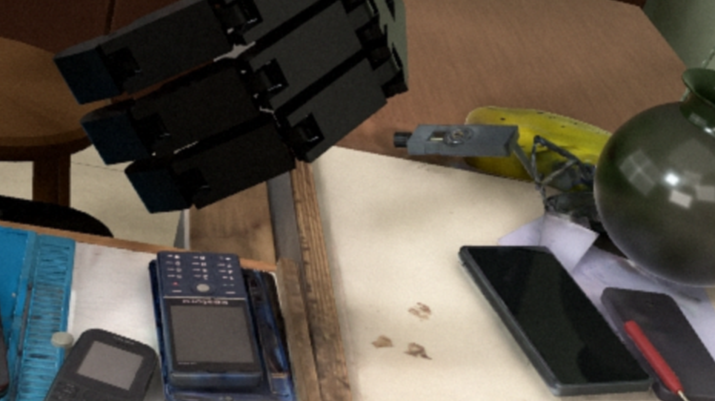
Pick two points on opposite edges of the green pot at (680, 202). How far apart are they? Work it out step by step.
Physical size ≈ 17.4 cm
Edges: (697, 67), (697, 286)
Size in pixels = 286 − 67 = 219 px
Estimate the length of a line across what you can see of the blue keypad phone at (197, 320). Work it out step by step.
Physical size ≈ 5.3 cm
Edges: (163, 324), (250, 315)
Size in pixels = √((250 − 163)² + (324 − 315)²) = 87 px
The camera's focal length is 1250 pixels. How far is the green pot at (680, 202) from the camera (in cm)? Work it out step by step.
Distance = focal length × physical size / size in pixels = 1250 × 17.4 / 219 = 99.3 cm
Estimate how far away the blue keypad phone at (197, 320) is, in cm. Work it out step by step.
Distance = focal length × physical size / size in pixels = 1250 × 5.3 / 87 = 76.1 cm
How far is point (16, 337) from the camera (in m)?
0.708
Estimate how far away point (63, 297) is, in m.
0.757
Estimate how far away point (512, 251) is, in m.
0.945
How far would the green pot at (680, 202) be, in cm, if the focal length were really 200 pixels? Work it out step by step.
Distance = focal length × physical size / size in pixels = 200 × 17.4 / 219 = 15.9 cm
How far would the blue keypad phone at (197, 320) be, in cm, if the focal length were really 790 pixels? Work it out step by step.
Distance = focal length × physical size / size in pixels = 790 × 5.3 / 87 = 48.1 cm
